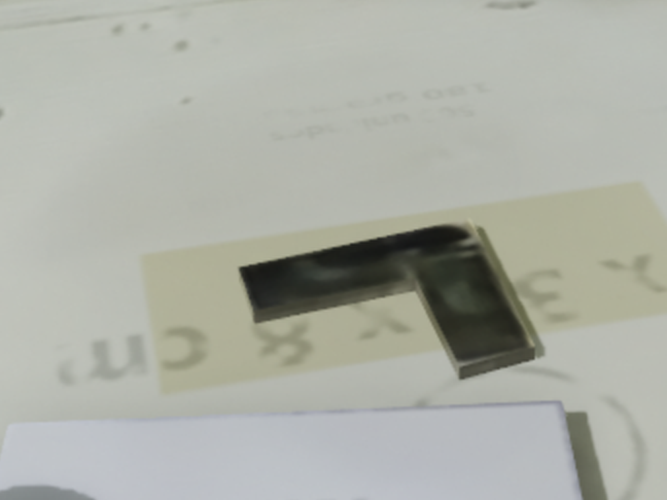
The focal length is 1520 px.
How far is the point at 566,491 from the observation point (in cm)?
22.8

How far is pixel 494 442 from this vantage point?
0.778 ft

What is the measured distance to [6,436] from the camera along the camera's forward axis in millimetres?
244

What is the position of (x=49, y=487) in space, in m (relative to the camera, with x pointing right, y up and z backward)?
(-0.043, -0.036, -0.234)

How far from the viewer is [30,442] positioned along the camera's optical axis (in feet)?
0.795

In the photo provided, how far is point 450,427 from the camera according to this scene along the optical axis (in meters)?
0.241

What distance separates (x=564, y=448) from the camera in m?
0.236

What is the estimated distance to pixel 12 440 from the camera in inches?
9.56

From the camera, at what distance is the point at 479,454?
0.235 m

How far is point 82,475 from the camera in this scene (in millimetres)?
235

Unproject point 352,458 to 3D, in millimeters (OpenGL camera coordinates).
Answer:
(3, -32, -236)
